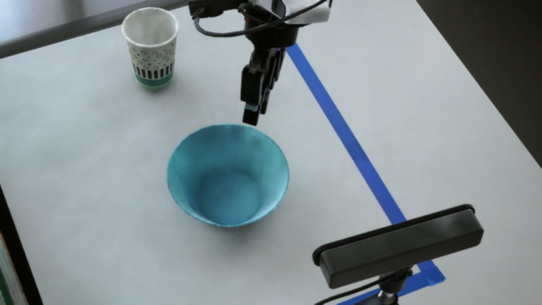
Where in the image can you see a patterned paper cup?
(158,55)

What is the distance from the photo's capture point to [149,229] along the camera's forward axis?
4.563 ft

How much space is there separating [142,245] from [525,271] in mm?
542

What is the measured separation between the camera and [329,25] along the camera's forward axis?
1.65 m

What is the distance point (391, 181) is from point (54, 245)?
499 mm

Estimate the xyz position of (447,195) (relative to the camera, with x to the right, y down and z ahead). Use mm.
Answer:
(261, 63, 1451)

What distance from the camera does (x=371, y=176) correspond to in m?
1.46

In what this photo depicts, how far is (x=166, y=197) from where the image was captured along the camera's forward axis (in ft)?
4.68

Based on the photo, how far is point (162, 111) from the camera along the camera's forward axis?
152.1 cm

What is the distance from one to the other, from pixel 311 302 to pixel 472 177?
330 mm

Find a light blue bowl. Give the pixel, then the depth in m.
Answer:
(228,173), 1.453 m

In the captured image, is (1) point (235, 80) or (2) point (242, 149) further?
(1) point (235, 80)

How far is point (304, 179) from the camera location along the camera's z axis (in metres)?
1.46

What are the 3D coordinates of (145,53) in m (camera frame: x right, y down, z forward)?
(-0.187, -0.148, 1.460)

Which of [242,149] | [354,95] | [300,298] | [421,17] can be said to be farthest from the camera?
[421,17]

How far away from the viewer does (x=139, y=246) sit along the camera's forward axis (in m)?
1.37

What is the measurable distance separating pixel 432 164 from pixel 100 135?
50.6cm

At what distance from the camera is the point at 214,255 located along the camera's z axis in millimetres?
1370

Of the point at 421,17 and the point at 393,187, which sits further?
the point at 421,17
